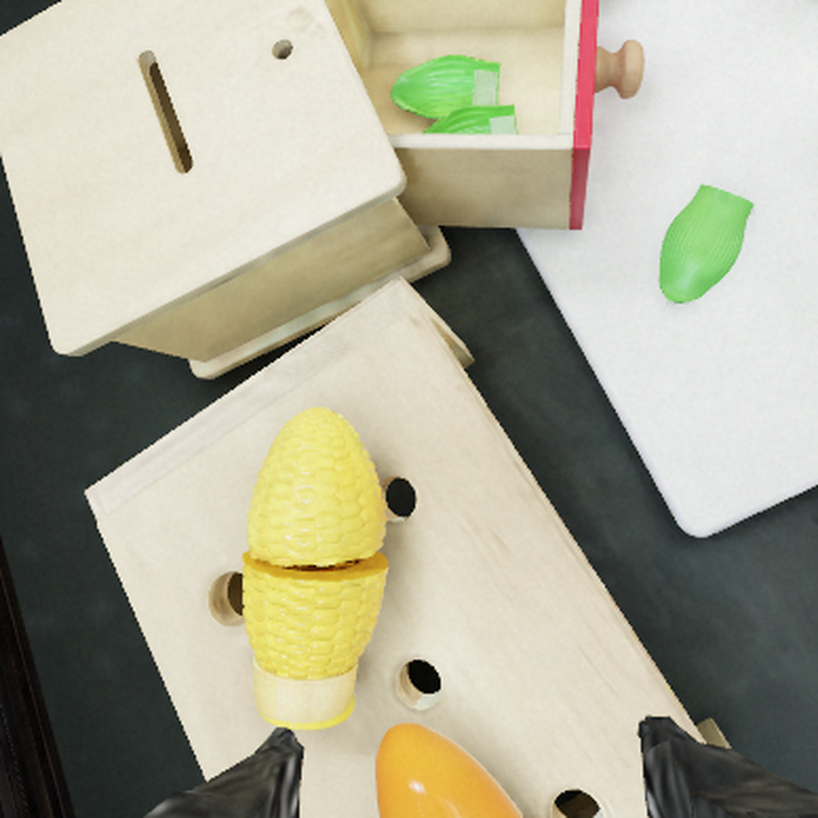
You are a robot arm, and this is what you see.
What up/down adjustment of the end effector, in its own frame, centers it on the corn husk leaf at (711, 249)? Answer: up: 2.7 in
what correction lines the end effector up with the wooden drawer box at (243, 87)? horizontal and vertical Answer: left: 3.0 in, up: 5.2 in
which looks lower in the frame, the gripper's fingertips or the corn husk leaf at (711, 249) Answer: the gripper's fingertips
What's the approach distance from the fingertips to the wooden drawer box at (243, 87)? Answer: 7.0 in
